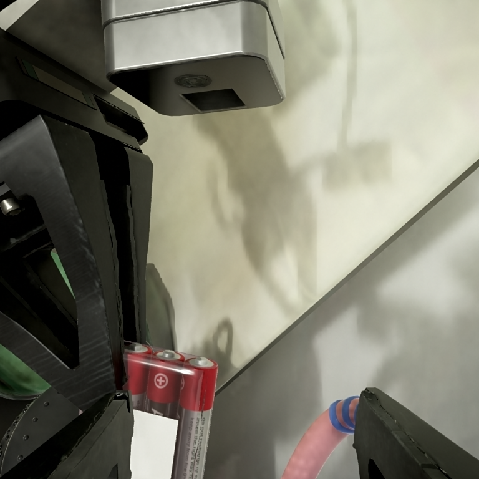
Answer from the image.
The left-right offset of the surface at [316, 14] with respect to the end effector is 0.058 m right.
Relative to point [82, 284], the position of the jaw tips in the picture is lower.
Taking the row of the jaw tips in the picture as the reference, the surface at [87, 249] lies above it.
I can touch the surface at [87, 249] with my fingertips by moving 0.042 m left, 0.023 m up and 0.036 m forward.
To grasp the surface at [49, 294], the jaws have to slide left.
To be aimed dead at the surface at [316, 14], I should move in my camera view up.
